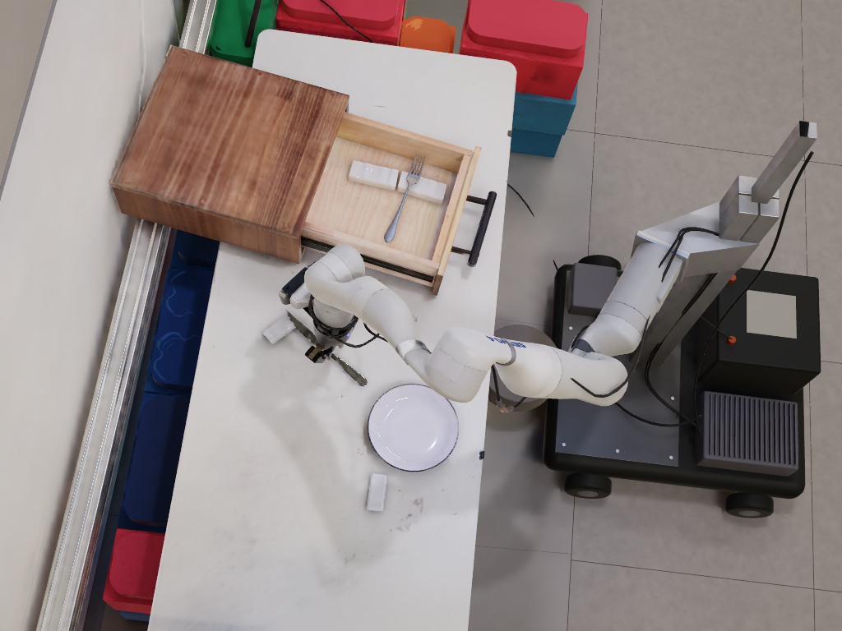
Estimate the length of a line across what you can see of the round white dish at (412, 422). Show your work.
Physical size: about 18.2 cm
Opposite edges: (367, 428), (458, 428)
Size in pixels = 458 - 367 = 91 px
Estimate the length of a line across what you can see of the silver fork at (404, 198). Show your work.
Physical size: about 20.6 cm
Opposite edges: (386, 242), (422, 155)
Size in pixels = sqrt((422 - 386)^2 + (242 - 155)^2) = 94 px
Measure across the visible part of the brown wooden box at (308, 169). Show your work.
Physical size: about 37.3 cm
Opposite edges: (283, 259), (332, 90)
Size in pixels = sqrt((332 - 283)^2 + (259 - 90)^2) = 176 px
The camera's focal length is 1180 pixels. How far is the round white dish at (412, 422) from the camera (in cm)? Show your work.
Distance = focal length * physical size / size in pixels = 1180 * 18.2 / 91 = 236.0 cm
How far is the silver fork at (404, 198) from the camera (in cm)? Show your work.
Distance = focal length * physical size / size in pixels = 1180 * 20.6 / 94 = 258.6 cm
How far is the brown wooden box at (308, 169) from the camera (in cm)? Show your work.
Distance = focal length * physical size / size in pixels = 1180 * 37.3 / 176 = 250.1 cm
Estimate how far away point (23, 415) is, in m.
2.03
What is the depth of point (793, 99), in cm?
340.2
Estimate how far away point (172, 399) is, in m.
2.57
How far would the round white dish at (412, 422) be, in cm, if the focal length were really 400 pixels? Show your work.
Distance = focal length * physical size / size in pixels = 400 * 18.2 / 91 = 80.0 cm
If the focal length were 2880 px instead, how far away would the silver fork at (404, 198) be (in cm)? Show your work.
Distance = focal length * physical size / size in pixels = 2880 * 20.6 / 94 = 631.1 cm
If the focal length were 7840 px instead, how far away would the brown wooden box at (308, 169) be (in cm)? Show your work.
Distance = focal length * physical size / size in pixels = 7840 * 37.3 / 176 = 1661.5 cm
